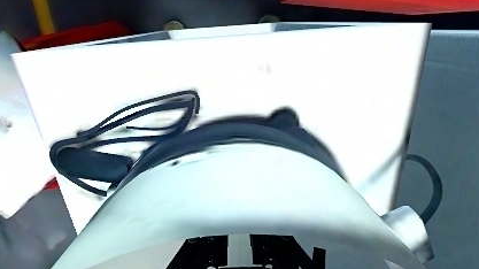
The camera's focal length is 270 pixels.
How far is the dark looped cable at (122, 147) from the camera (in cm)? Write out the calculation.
Real span ≈ 13.6 cm
Edge pixels: (65, 177), (199, 108)
Apparent span = √((199 − 65)² + (177 − 108)²) = 151 px
Depth = focal length × real span ÷ apparent span = 270 × 13.6 ÷ 151 = 24.3 cm
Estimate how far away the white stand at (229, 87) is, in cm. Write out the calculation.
Real span ≈ 34.8 cm
Edge pixels: (22, 51), (413, 120)
Apparent span = √((413 − 22)² + (120 − 51)²) = 397 px
Depth = focal length × real span ÷ apparent span = 270 × 34.8 ÷ 397 = 23.7 cm
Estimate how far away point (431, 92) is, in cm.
41.3
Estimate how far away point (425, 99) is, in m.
0.42
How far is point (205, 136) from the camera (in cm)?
22.2
